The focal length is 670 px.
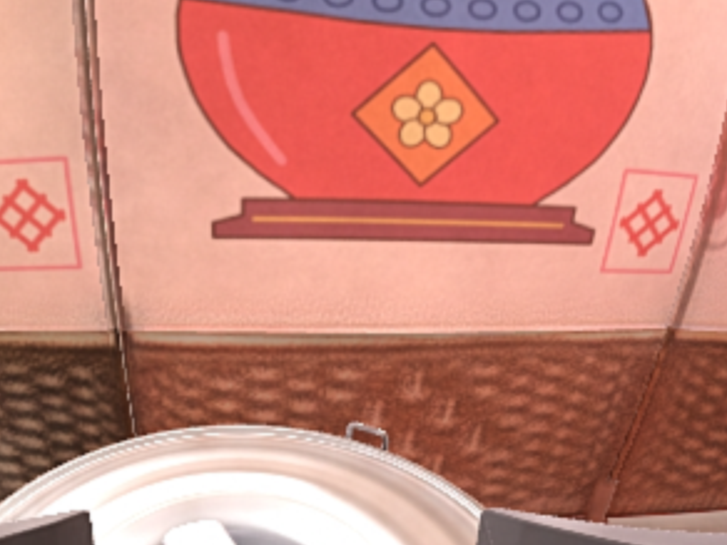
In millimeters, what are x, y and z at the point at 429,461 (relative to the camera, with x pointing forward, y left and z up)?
(634, -67, -183)

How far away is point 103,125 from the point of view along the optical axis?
1.426 ft

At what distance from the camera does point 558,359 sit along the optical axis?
591mm

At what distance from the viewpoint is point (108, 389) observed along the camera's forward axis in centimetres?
54.5

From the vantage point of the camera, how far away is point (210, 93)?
1.430 feet

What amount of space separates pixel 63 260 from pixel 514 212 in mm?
349

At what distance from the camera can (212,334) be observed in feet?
1.744

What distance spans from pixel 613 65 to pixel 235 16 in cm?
27.3

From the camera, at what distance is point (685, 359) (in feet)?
2.005

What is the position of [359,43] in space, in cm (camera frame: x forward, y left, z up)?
(43.3, 0.0, 15.3)

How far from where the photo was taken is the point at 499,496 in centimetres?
67.4

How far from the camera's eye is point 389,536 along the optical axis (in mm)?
296

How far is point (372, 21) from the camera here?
1.400 ft

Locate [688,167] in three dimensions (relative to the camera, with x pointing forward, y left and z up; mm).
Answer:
(511, -271, 88)
